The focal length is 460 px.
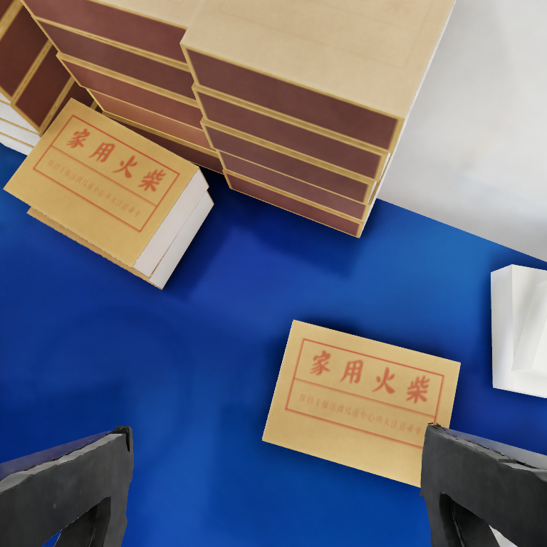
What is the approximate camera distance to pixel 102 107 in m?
0.160

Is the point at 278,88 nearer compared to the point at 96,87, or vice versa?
the point at 278,88

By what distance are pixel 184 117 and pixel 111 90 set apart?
0.025 m

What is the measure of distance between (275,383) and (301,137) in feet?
0.259

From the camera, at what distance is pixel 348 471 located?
0.469 feet

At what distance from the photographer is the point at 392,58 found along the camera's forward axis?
9.3 centimetres

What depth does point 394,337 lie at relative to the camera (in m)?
0.151

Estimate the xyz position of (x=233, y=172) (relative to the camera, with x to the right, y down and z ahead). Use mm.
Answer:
(-13, -33, 152)

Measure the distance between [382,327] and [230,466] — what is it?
6.6 cm

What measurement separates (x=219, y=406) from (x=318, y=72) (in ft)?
0.344

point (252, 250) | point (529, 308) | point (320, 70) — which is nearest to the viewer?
point (320, 70)

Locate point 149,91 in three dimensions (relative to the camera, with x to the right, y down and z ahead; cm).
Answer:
(-3.5, -5.1, 13.1)

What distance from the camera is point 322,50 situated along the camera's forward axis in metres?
0.094

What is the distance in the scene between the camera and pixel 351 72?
0.093 meters

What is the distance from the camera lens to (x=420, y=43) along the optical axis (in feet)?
0.305

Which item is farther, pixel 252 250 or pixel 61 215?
pixel 252 250

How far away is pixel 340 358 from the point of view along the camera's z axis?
0.136 metres
